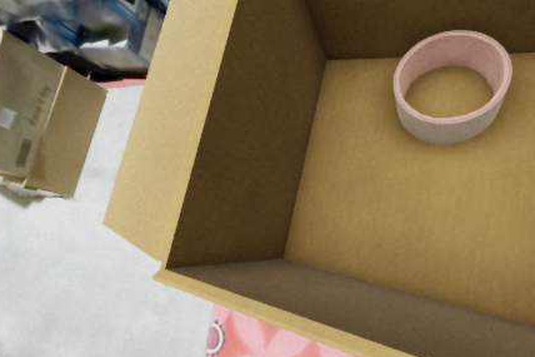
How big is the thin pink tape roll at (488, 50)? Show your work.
Real span ≈ 9.5 cm
Edge pixels: (453, 30), (453, 142)
Apparent span = 142 − 30 = 112 px
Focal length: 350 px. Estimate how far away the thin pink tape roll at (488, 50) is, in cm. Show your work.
Depth = focal length × real span / apparent span = 350 × 9.5 / 112 = 29.7 cm
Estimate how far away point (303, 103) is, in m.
0.35
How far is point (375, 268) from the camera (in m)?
0.32
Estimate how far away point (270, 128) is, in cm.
29.8
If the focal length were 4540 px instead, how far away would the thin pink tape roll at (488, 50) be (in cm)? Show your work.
Depth = focal length × real span / apparent span = 4540 × 9.5 / 112 = 385.1 cm
